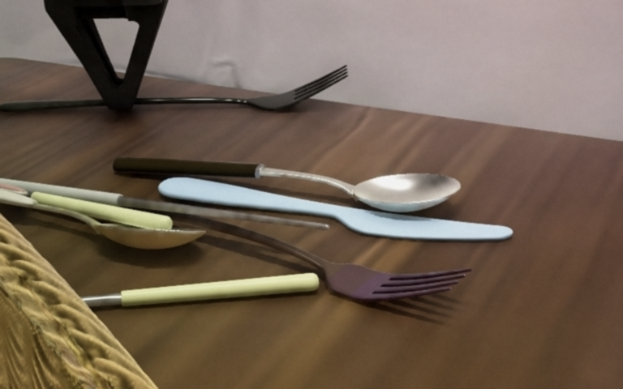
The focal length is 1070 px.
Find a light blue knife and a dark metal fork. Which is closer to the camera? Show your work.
Light blue knife: pixel (460, 231), depth ≈ 48.1 cm
Dark metal fork: pixel (304, 91), depth ≈ 64.6 cm
Comparison: 48.1 < 64.6
Closer: light blue knife
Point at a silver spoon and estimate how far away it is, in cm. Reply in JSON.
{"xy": [382, 188], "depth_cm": 52.0}
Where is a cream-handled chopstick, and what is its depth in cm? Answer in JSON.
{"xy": [109, 300], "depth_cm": 42.4}
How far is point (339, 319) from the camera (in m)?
0.417
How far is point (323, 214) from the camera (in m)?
0.501
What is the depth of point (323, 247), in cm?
47.4
